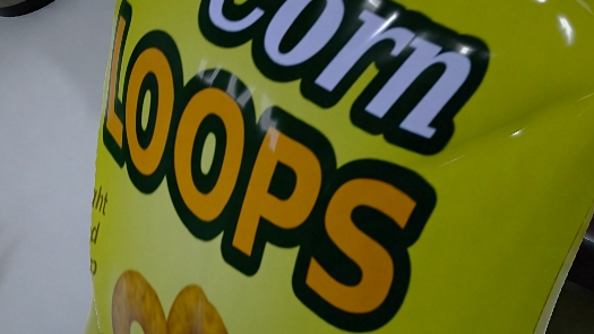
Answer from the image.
Say the depth of the yellow snack bag at <318, 28>.
(A) 9 in
(B) 6 in
(A) 9 in
which one is more distant pixel <475, 44> or pixel <183, 42>
(A) pixel <183, 42>
(B) pixel <475, 44>
(A) pixel <183, 42>
Quick one: depth of pixel <321, 68>?
(A) 9 in
(B) 15 in
(A) 9 in
What's the 3D distance the yellow snack bag at <318, 28> to pixel <475, 44>?
(A) 2 in
(B) 1 in
(C) 4 in
(B) 1 in
Between pixel <224, 156> and pixel <562, 206>, which is at greater depth?
(A) pixel <224, 156>
(B) pixel <562, 206>
(A) pixel <224, 156>
Range to pixel <334, 289>?
(A) 31 in
(B) 5 in
(C) 9 in
(D) 17 in
(C) 9 in
